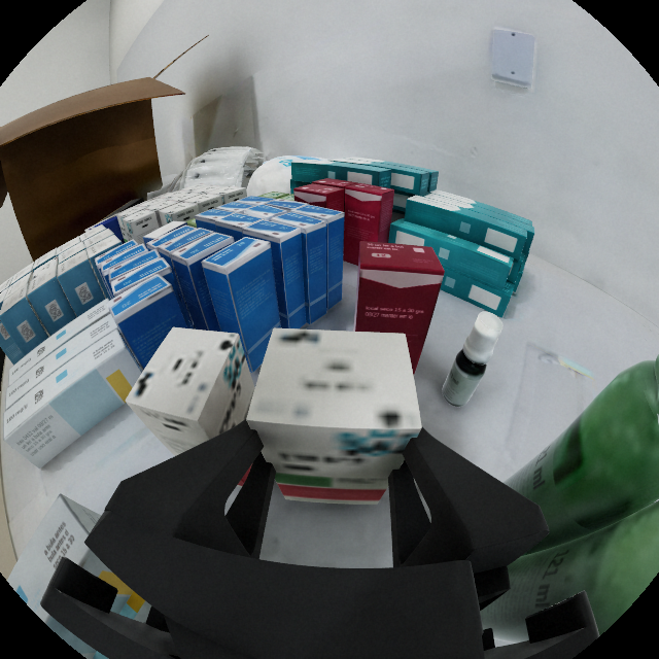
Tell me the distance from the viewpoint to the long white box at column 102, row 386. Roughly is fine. Around 17 cm
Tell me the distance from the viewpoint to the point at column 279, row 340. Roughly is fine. Around 10 cm
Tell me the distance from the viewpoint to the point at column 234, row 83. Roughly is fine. Around 68 cm
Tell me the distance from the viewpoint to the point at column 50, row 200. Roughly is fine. Around 42 cm
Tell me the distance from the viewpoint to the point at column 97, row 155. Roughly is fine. Around 46 cm
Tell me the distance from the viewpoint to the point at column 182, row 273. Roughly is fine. Around 19 cm
